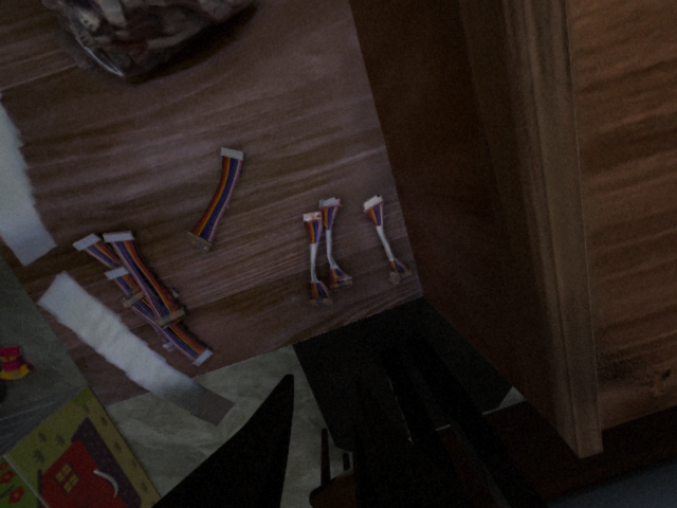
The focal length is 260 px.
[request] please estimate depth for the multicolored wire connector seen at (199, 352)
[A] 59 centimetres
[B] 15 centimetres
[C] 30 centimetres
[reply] [C] 30 centimetres
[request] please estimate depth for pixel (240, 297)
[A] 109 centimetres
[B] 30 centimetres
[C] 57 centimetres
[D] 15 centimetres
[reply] [B] 30 centimetres
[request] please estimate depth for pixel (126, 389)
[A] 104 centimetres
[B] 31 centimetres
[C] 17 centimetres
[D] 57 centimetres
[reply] [B] 31 centimetres
